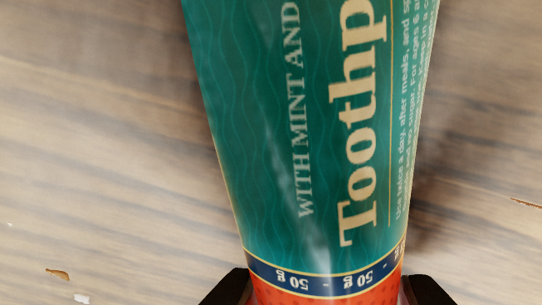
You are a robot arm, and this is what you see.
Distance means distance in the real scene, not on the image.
how far between the spot at pixel 314,291 and the spot at pixel 21,81
5.1cm
Camera-to-spot at pixel 363,206 range?
7.6cm
If I'm looking through this camera, how far away is the spot at pixel 314,291?
8.2cm
How far off is the spot at pixel 363,206 from the spot at pixel 119,303?
6.3cm
please estimate depth for the spot at pixel 291,205
7.5cm
